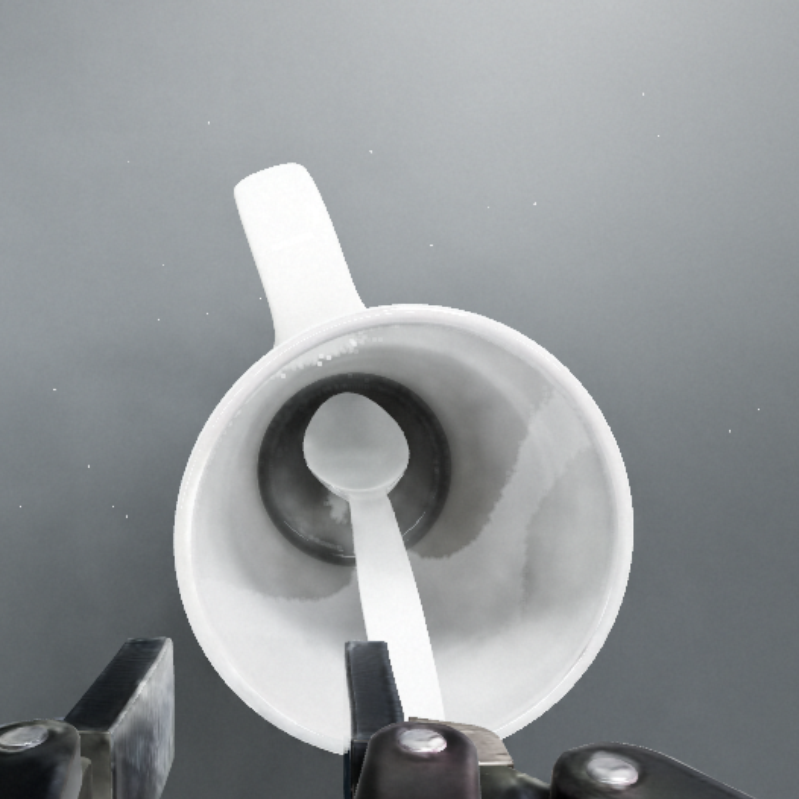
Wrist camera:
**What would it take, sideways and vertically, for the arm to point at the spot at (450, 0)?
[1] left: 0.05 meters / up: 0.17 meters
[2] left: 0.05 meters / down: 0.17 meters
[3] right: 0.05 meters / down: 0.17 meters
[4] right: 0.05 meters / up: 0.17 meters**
[4]

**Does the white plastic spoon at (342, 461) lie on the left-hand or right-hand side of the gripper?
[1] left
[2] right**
[2]

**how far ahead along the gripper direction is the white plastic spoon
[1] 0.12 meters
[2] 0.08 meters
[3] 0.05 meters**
[1]

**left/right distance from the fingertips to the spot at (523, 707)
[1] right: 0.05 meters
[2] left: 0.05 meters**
[1]

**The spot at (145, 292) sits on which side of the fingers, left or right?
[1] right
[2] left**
[2]

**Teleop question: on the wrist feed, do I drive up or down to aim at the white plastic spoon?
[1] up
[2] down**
[1]

